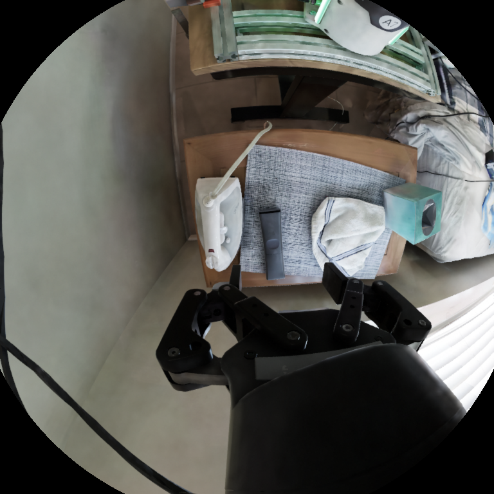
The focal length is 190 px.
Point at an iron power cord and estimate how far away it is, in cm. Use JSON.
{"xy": [213, 193], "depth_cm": 28.0}
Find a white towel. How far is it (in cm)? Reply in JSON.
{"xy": [341, 228], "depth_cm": 43.1}
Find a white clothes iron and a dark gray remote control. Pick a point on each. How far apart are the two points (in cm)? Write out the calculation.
White clothes iron: pixel (229, 231), depth: about 42.8 cm
Dark gray remote control: pixel (271, 224), depth: about 43.5 cm
Offset in the image plane: about 9.7 cm
Depth offset = 43.5 - 42.8 = 0.7 cm
Total distance = sqrt(offset in the image plane^2 + depth offset^2) = sqrt(9.7^2 + 0.7^2) = 9.7 cm
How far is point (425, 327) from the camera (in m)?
0.06
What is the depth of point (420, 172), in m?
0.51
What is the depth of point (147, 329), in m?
0.49
